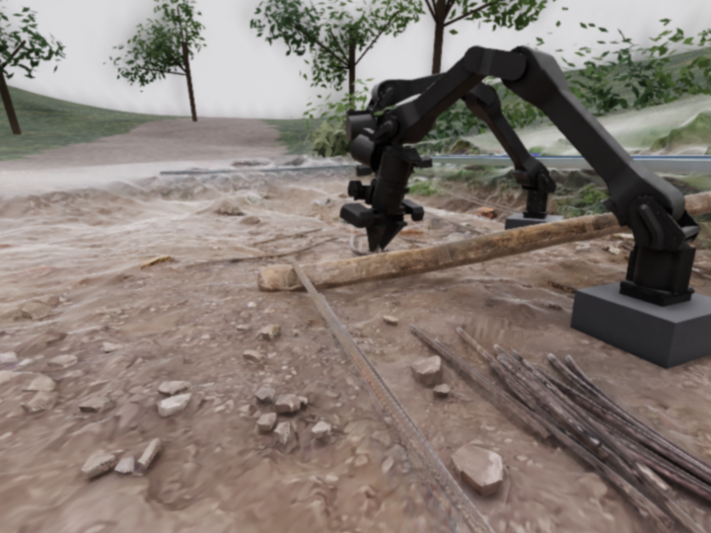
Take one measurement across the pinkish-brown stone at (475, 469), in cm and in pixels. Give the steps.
True size ≈ 3.3 cm
Opposite edges: (465, 482), (492, 452)
Size in the image = √((492 - 465)² + (482 - 452)²) = 40 px
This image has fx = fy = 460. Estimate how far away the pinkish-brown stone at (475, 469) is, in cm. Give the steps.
Depth = focal length × true size / size in the image = 460 × 3.3 / 40 = 38.0 cm
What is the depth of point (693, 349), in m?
0.56
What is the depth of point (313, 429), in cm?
43.0
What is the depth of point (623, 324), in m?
0.58
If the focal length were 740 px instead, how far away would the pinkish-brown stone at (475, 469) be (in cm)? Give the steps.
Depth = focal length × true size / size in the image = 740 × 3.3 / 40 = 61.0 cm
